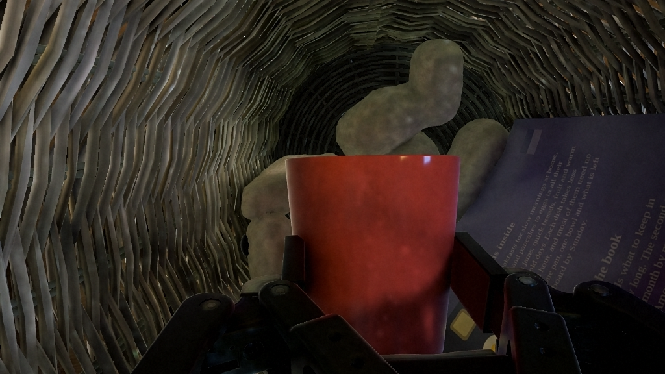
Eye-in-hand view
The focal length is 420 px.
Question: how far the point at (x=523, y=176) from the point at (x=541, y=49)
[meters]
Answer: 0.066m

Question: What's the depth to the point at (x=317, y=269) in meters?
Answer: 0.151m

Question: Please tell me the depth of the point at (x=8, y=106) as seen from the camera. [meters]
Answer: 0.090m

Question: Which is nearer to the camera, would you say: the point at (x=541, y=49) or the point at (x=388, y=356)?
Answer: the point at (x=388, y=356)

